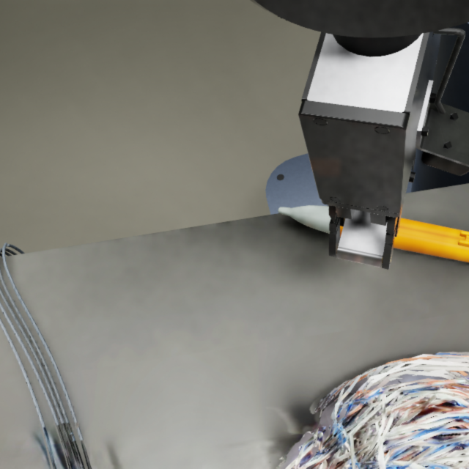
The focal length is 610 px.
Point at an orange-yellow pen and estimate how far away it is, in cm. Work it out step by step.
Position in the image: (422, 243)
Edges: (438, 256), (444, 226)
Apparent size = √((444 − 438)² + (256 − 226)²) = 31 px
True size ≈ 2.2 cm
Distance = focal length × true size / apparent size = 610 × 2.2 / 31 = 43.3 cm
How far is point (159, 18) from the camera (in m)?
1.702
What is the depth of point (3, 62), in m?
1.778
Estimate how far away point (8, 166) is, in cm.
158.9
